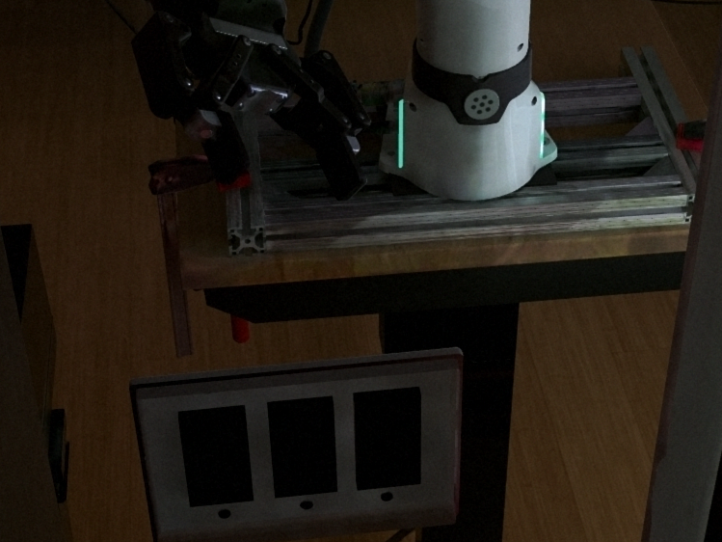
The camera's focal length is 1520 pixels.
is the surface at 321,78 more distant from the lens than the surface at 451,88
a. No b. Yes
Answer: a
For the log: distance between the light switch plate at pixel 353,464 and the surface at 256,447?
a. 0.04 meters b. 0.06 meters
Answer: b
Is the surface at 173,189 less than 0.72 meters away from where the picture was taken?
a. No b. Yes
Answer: a
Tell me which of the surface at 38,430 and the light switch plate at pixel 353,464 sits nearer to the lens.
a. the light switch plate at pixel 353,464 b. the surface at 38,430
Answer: a
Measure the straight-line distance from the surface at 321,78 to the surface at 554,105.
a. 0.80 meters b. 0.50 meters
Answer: a
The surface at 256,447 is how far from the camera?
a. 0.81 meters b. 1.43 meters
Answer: a
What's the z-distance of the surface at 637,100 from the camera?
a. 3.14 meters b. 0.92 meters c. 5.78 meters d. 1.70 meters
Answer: d
